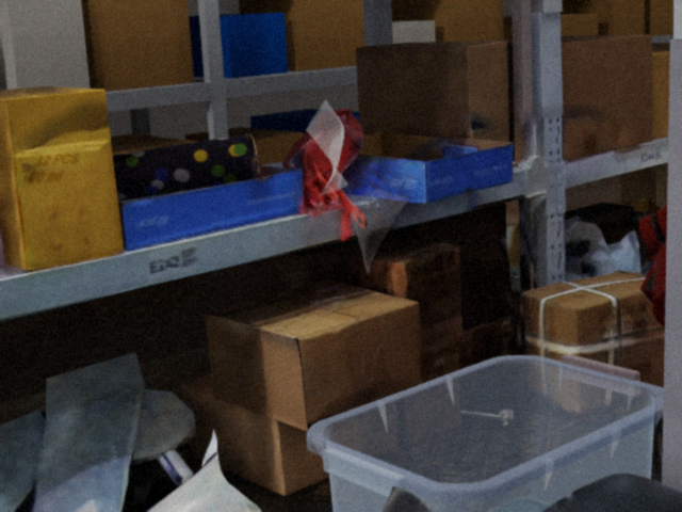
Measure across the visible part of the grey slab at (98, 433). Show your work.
Physical size ~ 13.8 cm
Edge pixels: (46, 426), (136, 439)
Apparent size = sqrt((136 - 46)**2 + (439 - 426)**2) = 91 px
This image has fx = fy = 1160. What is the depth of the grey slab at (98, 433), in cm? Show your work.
Depth = focal length * physical size / apparent size = 1160 * 13.8 / 91 = 175.9 cm
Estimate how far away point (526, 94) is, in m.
2.09
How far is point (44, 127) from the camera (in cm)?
144.3
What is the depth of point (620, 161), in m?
2.31
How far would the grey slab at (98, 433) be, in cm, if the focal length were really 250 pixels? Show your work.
Depth = focal length * physical size / apparent size = 250 * 13.8 / 91 = 37.9 cm
